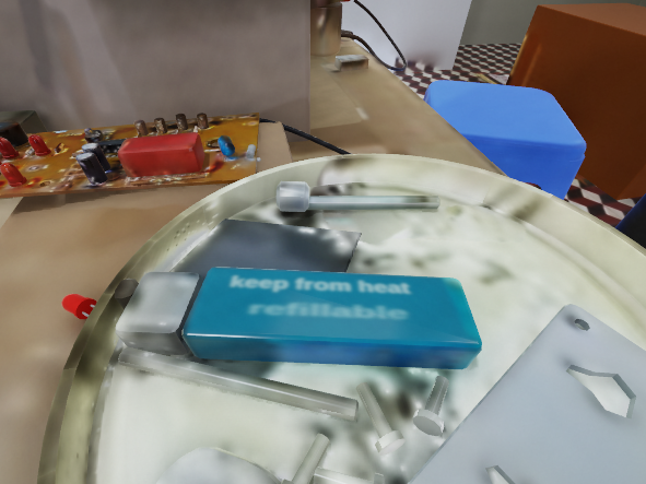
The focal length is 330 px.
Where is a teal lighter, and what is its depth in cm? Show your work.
Location: (338, 314)
Opposite edges: (123, 308), (475, 323)
Size in the image = √((475 − 123)² + (323 − 308)²) = 352 px
Real size ≈ 8.1 cm
Depth = focal length × real size ÷ size in the image = 330 × 8.1 ÷ 352 = 7.6 cm
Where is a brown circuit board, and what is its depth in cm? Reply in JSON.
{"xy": [98, 152], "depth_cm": 13.0}
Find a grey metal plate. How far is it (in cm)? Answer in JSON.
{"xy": [536, 451], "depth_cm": 6.5}
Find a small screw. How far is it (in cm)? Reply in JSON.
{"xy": [319, 477], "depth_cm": 6.0}
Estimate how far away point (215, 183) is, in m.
0.132
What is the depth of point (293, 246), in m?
0.104
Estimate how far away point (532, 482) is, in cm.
6.1
